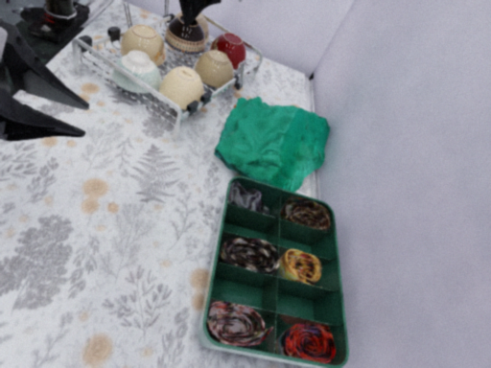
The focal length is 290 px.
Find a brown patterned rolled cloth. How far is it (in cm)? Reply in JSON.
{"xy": [315, 218], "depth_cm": 62.6}
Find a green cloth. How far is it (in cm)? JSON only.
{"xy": [267, 130], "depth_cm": 75.4}
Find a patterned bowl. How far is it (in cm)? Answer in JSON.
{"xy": [183, 39], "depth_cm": 76.7}
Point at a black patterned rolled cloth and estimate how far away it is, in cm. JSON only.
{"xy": [256, 256], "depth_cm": 51.3}
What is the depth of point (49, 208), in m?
0.51
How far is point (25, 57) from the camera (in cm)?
28.6
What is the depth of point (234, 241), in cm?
52.2
